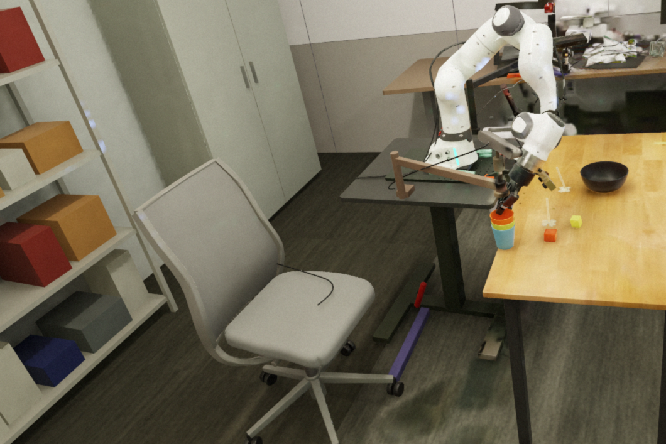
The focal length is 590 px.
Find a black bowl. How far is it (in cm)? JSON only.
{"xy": [616, 173], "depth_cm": 222.0}
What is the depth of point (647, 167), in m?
2.277
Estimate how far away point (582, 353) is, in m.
2.515
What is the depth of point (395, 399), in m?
2.468
